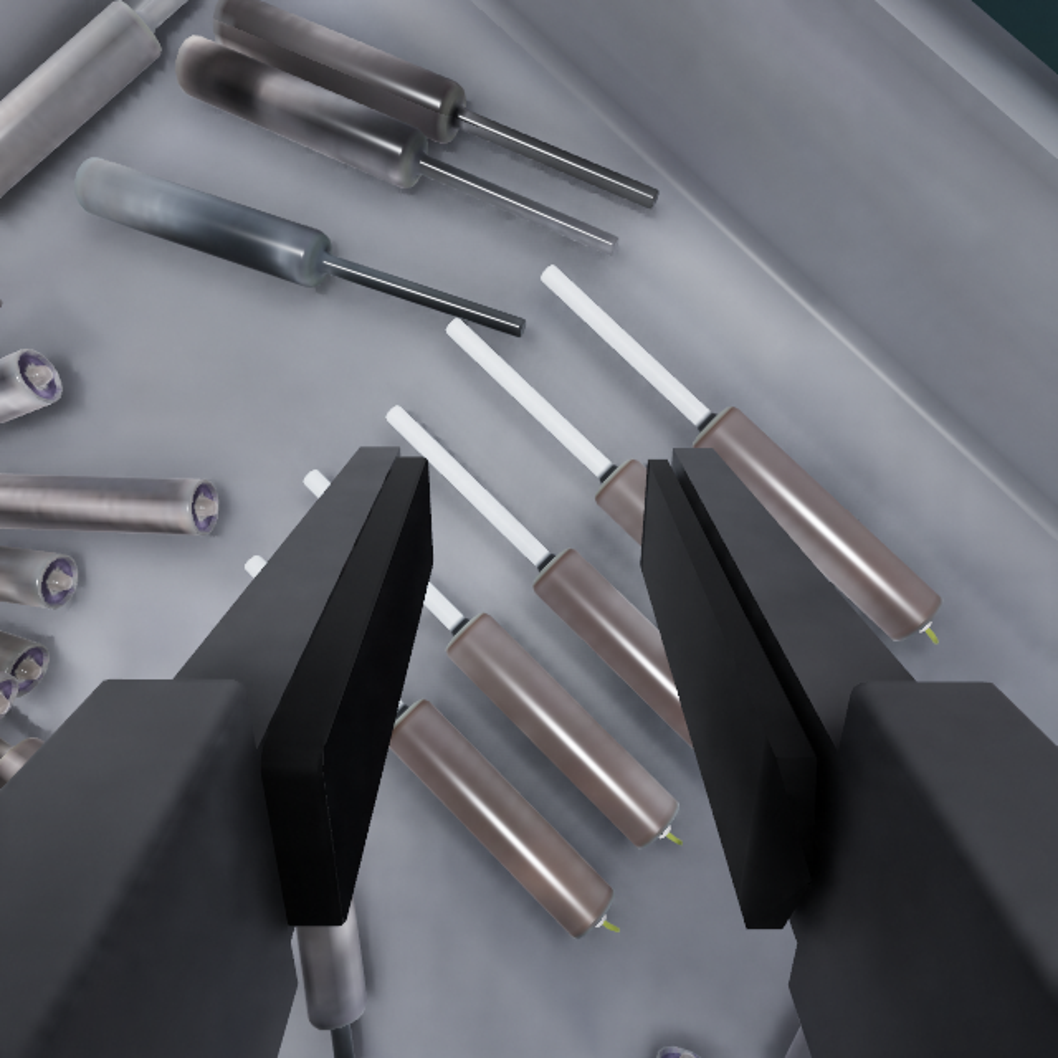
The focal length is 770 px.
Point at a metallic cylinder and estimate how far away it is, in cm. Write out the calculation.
Position in the image: (156, 197)
Edges: (74, 179), (524, 328)
Size in the image = sqrt((524 - 74)**2 + (328 - 179)**2) = 474 px
Actual size ~ 8.8 cm
Depth = focal length * actual size / size in the image = 770 * 8.8 / 474 = 14.3 cm
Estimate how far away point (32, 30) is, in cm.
14.4
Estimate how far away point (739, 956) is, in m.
0.14
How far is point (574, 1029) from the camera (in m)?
0.14
